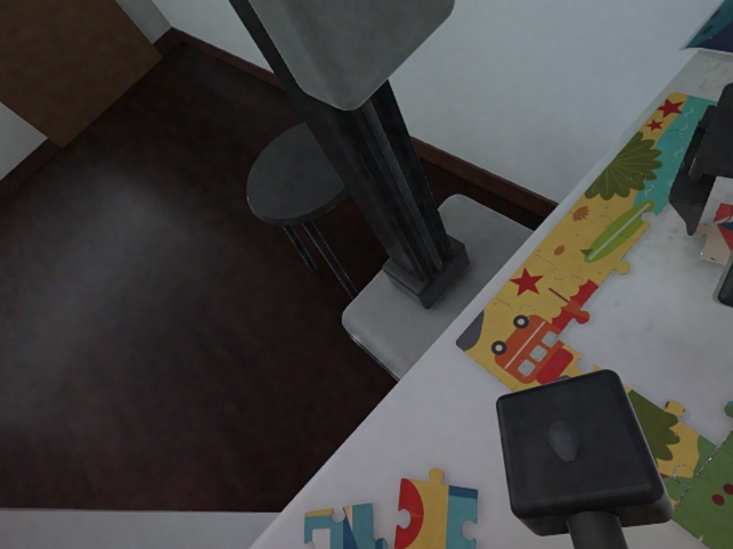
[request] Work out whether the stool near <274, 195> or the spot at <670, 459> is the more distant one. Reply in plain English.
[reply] Between the spot at <670, 459> and the stool near <274, 195>, the one that lies farther from the camera is the stool near <274, 195>.
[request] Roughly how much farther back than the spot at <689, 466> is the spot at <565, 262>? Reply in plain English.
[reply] The extra depth of the spot at <565, 262> over the spot at <689, 466> is 0.093 metres.
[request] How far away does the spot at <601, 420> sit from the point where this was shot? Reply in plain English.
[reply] From the lens, the spot at <601, 420> is about 0.123 metres away.
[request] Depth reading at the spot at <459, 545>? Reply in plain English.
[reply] Relative to the camera, the spot at <459, 545> sits at a depth of 0.276 metres.
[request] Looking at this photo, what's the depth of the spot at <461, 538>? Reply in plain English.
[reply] The spot at <461, 538> lies at roughly 0.277 metres from the camera.
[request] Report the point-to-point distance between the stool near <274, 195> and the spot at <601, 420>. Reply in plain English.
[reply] The distance separating the stool near <274, 195> and the spot at <601, 420> is roughly 0.943 metres.
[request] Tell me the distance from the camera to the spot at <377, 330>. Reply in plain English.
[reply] The z-distance from the camera to the spot at <377, 330> is 1.001 metres.
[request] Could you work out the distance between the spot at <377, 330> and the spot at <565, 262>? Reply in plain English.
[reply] The straight-line distance between the spot at <377, 330> and the spot at <565, 262> is 0.686 metres.
